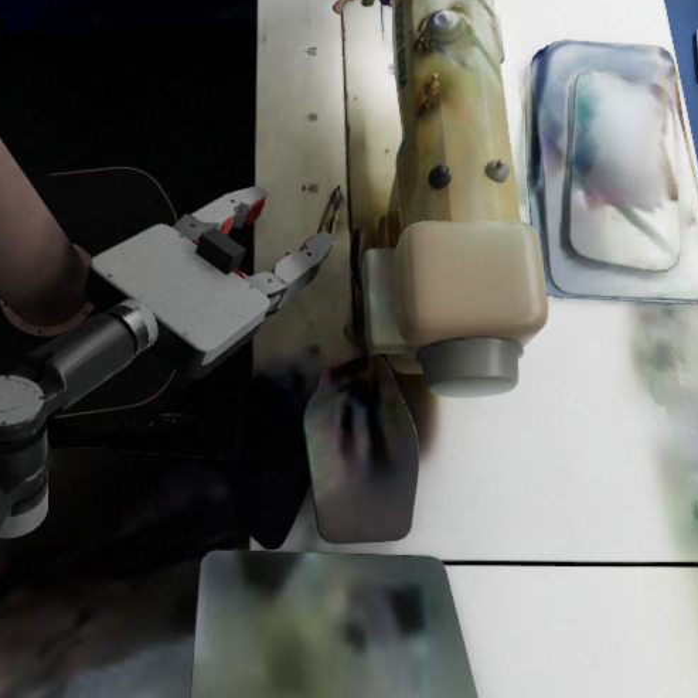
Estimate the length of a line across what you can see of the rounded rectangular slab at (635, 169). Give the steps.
True size ≈ 18.1 cm
Edges: (542, 178), (693, 165)
Size in pixels = √((693 − 542)² + (178 − 165)²) = 152 px
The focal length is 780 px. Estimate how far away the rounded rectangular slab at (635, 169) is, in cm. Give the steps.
Distance from the camera = focal length × true size ÷ size in pixels = 780 × 18.1 ÷ 152 = 92.9 cm
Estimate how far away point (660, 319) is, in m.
0.890
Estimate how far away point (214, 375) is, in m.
1.660
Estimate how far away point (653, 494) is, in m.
0.825
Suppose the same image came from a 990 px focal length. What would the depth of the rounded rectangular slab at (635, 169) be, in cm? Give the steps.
Distance from the camera = focal length × true size ÷ size in pixels = 990 × 18.1 ÷ 152 = 117.9 cm
